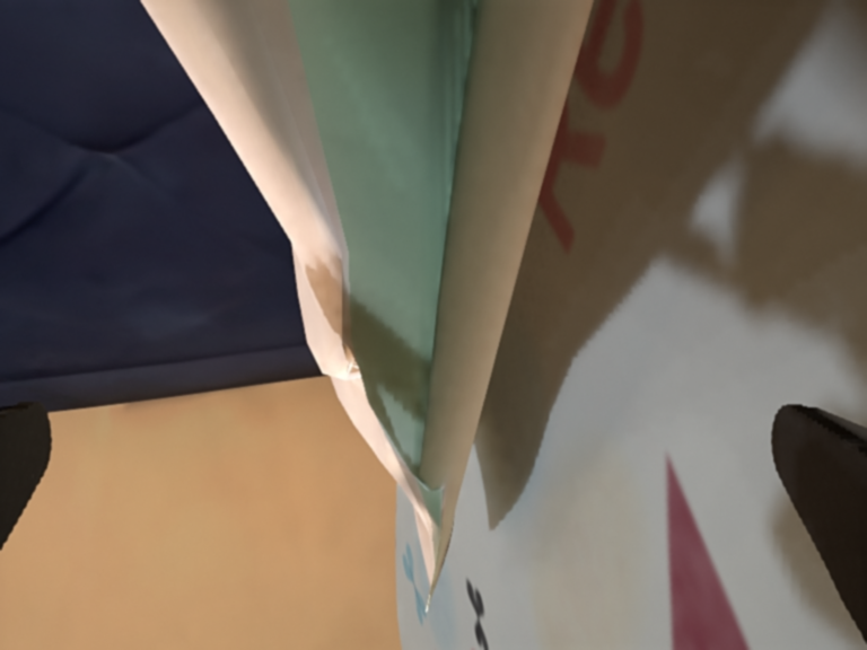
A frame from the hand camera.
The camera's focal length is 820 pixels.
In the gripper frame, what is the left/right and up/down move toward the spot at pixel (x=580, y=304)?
2.1 inches to the right / 2.1 inches down

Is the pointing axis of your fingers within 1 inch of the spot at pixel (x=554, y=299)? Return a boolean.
false

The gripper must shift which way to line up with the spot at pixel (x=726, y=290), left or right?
right

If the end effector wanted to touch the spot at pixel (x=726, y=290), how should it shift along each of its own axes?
3.0 inches to the right / 1.0 inches down / 4.5 inches forward

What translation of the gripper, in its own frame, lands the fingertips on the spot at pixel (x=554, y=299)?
1.9 inches to the right / 2.3 inches down / 8.1 inches forward

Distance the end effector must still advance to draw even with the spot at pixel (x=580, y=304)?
7.3 inches

